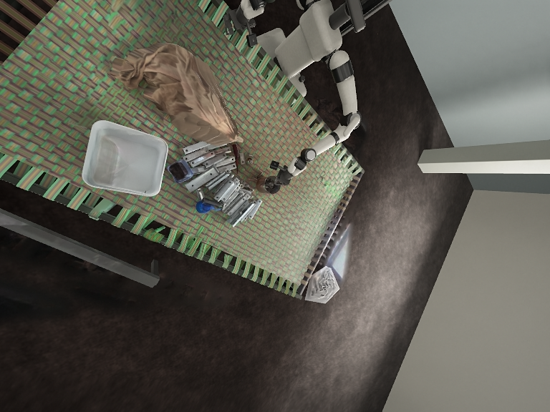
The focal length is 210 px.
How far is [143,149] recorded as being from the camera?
967mm

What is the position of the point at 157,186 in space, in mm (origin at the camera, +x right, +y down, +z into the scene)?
(-508, -85, 896)

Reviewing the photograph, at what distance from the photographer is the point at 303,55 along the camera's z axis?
109.4 centimetres

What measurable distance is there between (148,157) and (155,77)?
35.3cm

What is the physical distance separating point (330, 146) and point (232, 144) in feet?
1.83

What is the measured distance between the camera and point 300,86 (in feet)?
5.13

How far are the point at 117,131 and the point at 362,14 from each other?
107.8 centimetres

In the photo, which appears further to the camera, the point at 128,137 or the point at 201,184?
the point at 201,184

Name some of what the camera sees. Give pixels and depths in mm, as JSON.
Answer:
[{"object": "round copper-coloured container", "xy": [262, 189], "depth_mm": 1259}, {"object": "wide metal channel", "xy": [190, 186], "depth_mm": 1099}, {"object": "white plastic box", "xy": [114, 150], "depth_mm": 904}, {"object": "blue container", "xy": [181, 169], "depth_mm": 1061}, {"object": "brown cloth", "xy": [170, 69], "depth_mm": 956}]

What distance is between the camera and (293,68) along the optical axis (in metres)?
1.19

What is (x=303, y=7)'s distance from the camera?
0.96 metres

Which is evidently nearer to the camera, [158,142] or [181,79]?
[158,142]

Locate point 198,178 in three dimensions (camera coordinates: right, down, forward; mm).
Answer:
(-412, -148, 1112)

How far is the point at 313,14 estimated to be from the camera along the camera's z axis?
35.43 inches

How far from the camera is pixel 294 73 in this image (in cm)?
122.2

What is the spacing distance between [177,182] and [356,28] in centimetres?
104.0

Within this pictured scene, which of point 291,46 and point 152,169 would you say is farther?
point 291,46

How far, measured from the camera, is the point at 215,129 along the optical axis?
3.304 ft
